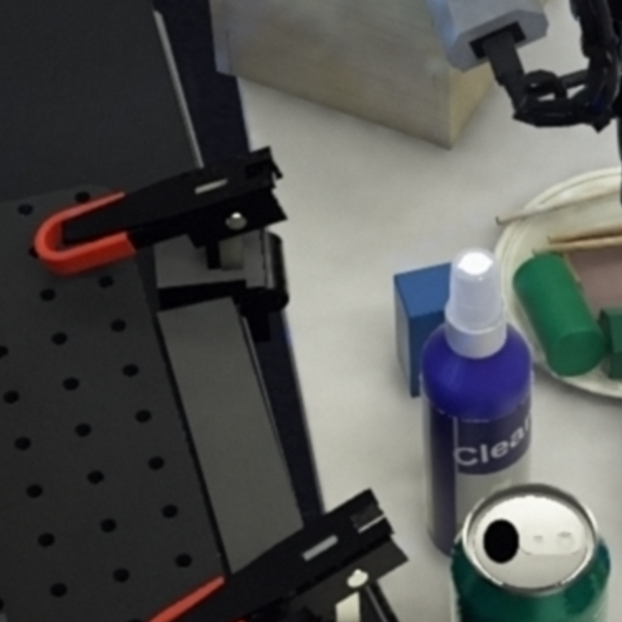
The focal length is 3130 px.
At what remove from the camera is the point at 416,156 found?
1.572 meters

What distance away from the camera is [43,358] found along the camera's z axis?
132.0 centimetres

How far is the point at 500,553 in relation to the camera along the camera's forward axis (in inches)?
49.87

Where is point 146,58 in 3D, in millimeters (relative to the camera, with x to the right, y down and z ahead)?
(-76, -116, 1449)

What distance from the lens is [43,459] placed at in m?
1.286

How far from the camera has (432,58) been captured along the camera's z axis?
1.528m

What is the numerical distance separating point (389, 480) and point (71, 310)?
19.1cm

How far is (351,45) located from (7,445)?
0.351 m

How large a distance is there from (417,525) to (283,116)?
26.6 cm

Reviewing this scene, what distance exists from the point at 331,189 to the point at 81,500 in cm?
33.6

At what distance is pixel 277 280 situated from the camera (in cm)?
135.2

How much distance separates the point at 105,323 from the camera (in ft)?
4.366

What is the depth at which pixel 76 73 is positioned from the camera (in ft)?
4.741

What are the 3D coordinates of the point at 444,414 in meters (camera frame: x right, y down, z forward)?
(0.057, 0.044, 1.328)
